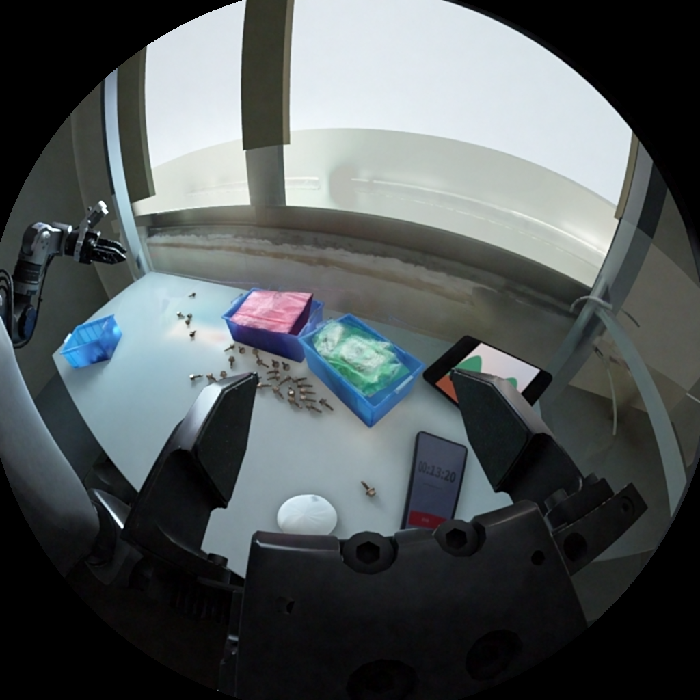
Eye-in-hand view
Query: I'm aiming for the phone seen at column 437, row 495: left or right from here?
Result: Right
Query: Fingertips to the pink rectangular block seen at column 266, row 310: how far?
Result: 28.9 centimeters
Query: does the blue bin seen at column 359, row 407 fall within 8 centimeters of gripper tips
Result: Nope
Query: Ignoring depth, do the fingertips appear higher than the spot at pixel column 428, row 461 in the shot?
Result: Yep
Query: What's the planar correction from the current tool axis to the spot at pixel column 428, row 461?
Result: 8.9 centimeters right; 17.1 centimeters down
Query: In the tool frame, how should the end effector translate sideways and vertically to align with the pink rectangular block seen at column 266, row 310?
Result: 11.3 centimeters left; 5.8 centimeters down
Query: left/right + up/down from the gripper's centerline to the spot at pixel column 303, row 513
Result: 4.5 centimeters left; 16.9 centimeters down
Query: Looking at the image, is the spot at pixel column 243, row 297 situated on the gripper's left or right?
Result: Left
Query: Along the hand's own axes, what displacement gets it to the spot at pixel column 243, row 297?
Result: 16.9 centimeters left; 5.1 centimeters down; 31.6 centimeters forward
